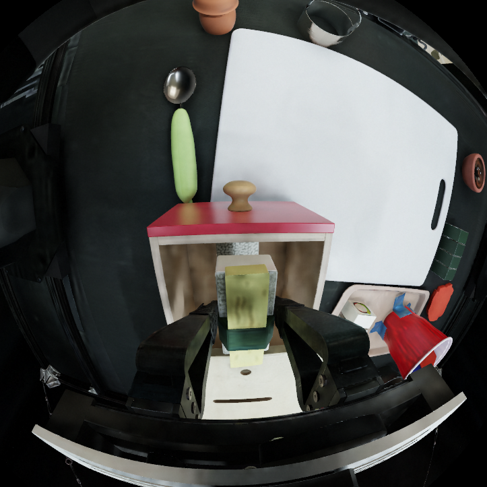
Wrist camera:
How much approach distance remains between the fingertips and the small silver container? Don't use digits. Eight centimetres.
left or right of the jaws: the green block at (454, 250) Right.
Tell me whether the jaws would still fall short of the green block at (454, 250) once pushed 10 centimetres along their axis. No.
